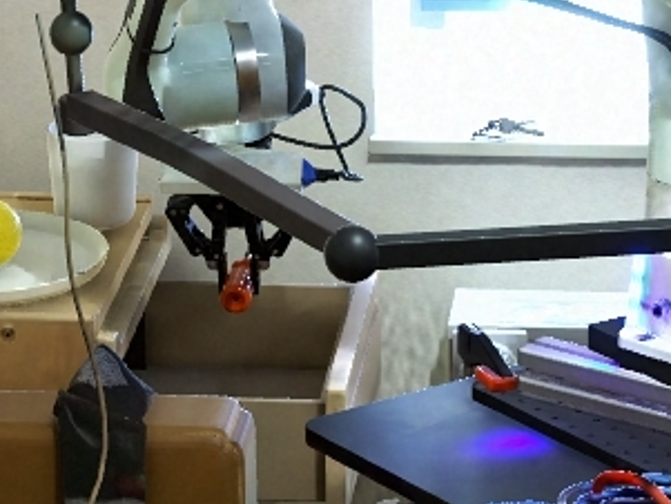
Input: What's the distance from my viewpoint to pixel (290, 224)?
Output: about 8.5 ft
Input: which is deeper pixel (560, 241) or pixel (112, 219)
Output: pixel (112, 219)
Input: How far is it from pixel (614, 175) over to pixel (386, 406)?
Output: about 2.4 ft
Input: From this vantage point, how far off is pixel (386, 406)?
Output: about 10.8 ft
